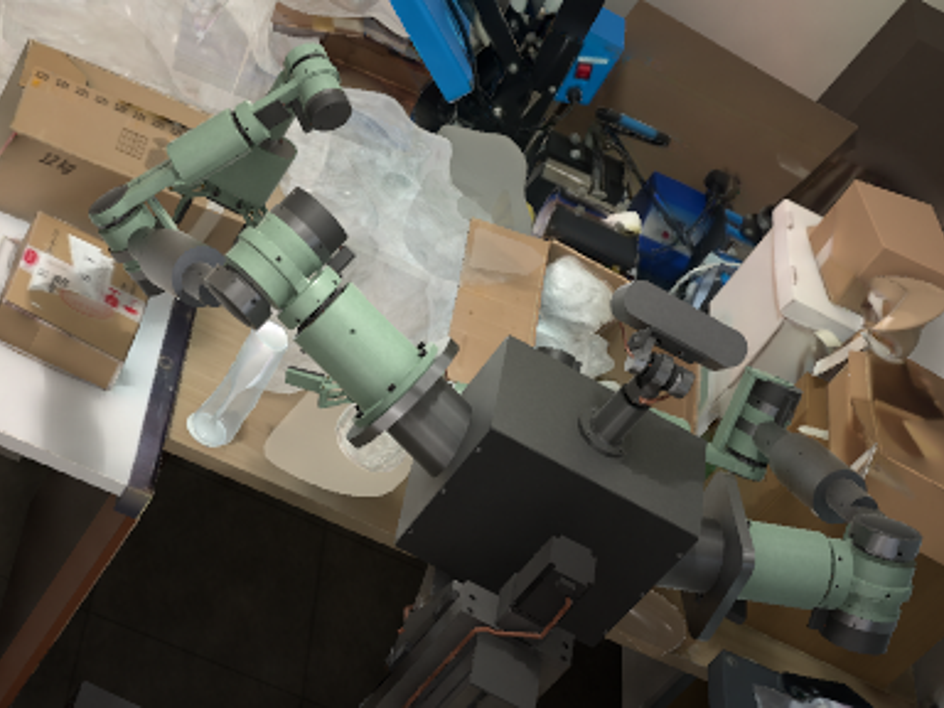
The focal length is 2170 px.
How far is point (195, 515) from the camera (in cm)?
409.4
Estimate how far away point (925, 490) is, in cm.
300.8
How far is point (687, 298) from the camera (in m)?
3.706
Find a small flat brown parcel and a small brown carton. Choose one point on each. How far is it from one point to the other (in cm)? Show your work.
Small flat brown parcel: at (55, 323), depth ≈ 291.4 cm
Small brown carton: at (866, 244), depth ≈ 322.0 cm
Difference across the image ≈ 117.1 cm
Depth difference = 322.0 - 291.4 = 30.6 cm
Distance = √(difference across the image² + depth difference²) = √(117.1² + 30.6²) = 121.0 cm
